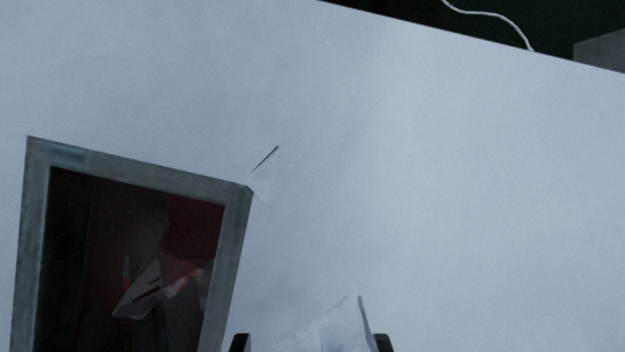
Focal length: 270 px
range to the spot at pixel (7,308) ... 21.8 cm.
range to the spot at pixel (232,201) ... 19.9 cm.
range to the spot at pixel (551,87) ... 18.4 cm.
